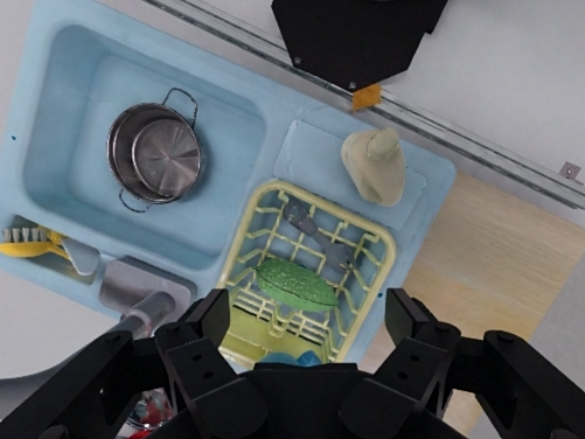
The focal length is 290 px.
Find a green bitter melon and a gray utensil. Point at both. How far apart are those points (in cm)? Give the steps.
Green bitter melon: pixel (301, 280), depth ≈ 29.4 cm
Gray utensil: pixel (338, 253), depth ≈ 32.0 cm
Difference across the image ≈ 4.8 cm
Depth difference = 32.0 - 29.4 = 2.6 cm
Straight-line distance = √(difference across the image² + depth difference²) = √(4.8² + 2.6²) = 5.5 cm
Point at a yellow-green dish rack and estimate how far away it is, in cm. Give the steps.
Location: (248, 339)
Opposite edges: (227, 256), (363, 321)
Apparent size = √((363 - 227)² + (321 - 256)²) = 151 px
Physical size ≈ 14.0 cm
Distance = focal length · physical size / apparent size = 290 · 14.0 / 151 = 26.9 cm
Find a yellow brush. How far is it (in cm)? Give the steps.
Location: (27, 245)
Opposite edges: (32, 256), (34, 227)
Apparent size = √((34 - 32)² + (256 - 227)²) = 29 px
Physical size ≈ 2.8 cm
Distance = focal length · physical size / apparent size = 290 · 2.8 / 29 = 28.0 cm
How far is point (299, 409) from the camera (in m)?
0.07
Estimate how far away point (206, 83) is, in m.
0.26
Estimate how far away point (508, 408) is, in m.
0.09
